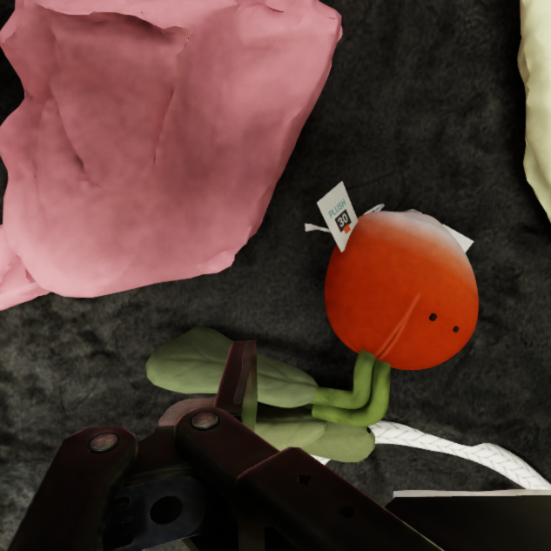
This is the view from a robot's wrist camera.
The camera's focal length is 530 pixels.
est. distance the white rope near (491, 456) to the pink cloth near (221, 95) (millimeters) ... 253
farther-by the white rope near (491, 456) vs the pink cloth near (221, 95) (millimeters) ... 97
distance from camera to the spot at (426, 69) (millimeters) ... 262
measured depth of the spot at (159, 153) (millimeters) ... 204
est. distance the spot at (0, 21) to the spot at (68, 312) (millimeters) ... 155
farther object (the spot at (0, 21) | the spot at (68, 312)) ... spot at (68, 312)
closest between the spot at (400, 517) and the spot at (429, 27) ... spot at (400, 517)
